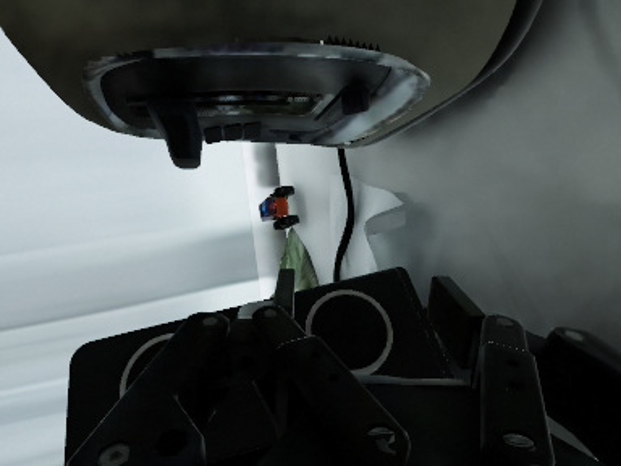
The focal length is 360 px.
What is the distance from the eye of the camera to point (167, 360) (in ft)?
0.301

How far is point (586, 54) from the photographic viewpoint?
0.128 meters

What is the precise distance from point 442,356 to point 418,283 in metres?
0.060

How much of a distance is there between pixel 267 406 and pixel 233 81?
0.412 feet

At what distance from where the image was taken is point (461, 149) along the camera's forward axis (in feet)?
0.620

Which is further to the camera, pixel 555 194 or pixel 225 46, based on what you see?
pixel 555 194

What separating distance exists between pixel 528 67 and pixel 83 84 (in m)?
0.170

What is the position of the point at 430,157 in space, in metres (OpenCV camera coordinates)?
(0.069, -0.043, 0.213)

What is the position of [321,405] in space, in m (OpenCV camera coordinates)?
(0.002, 0.036, 0.077)

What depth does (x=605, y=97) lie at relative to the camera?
0.124 m

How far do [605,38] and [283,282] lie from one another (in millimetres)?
136

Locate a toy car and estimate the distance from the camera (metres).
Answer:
[277, 206], 0.472 metres

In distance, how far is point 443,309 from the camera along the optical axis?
149 millimetres

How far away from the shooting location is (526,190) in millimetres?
157

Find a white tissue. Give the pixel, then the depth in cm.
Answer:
(367, 207), 28.7 cm

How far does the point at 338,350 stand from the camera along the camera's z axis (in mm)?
172

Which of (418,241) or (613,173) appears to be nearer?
(613,173)

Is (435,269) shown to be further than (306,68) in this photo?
Yes

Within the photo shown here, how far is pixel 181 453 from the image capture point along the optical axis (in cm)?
6.7
